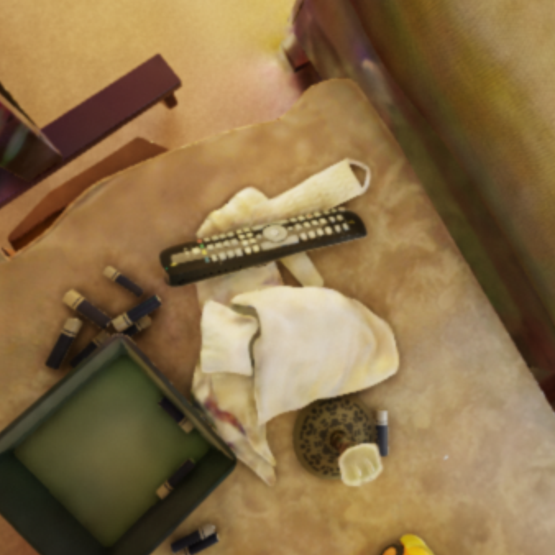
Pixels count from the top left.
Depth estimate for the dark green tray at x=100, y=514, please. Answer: Around 52.0 cm.
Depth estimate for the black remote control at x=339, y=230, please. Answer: Around 51.9 cm.
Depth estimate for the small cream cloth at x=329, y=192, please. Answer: Around 55.4 cm.
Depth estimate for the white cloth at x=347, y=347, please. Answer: Around 53.1 cm.
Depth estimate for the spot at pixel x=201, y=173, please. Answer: Around 53.8 cm.
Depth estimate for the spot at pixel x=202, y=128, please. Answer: Around 110.7 cm.
